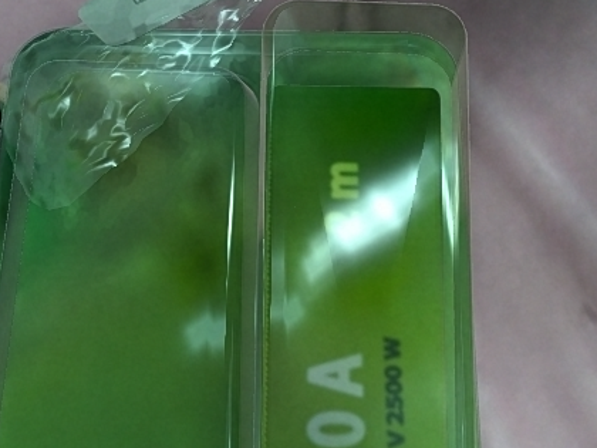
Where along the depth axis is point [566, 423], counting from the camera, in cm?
19.1 cm
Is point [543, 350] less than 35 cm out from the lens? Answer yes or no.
Yes
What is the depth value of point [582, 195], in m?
0.193 m
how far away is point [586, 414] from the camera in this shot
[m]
0.190 m
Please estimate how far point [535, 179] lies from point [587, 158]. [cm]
3.4 cm
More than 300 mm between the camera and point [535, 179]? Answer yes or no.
No
